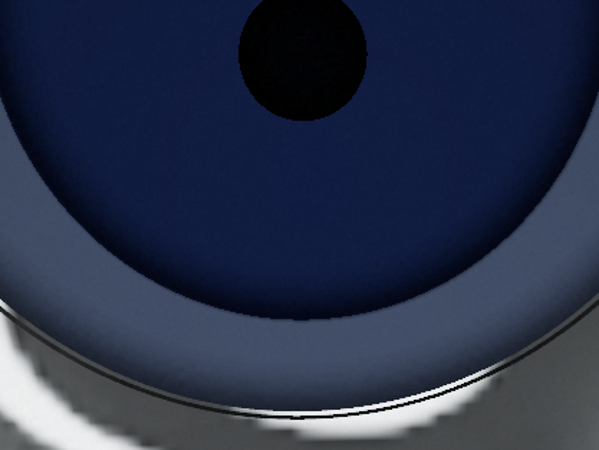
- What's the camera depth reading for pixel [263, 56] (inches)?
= 0.7
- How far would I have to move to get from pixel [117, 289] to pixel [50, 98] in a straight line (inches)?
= 0.3
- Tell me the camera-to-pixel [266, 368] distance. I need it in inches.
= 0.7
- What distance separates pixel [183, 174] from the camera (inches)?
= 0.7
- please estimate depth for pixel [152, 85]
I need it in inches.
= 0.7
